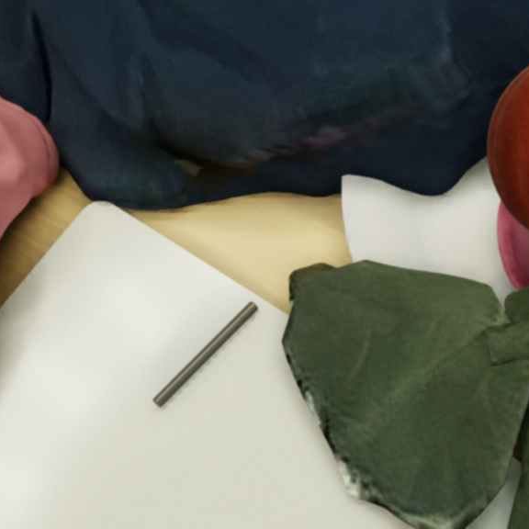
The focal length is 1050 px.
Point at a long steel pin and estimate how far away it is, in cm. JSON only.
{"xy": [186, 372], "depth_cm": 41.7}
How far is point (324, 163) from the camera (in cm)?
43.8
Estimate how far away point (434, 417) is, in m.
0.388
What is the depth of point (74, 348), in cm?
42.7
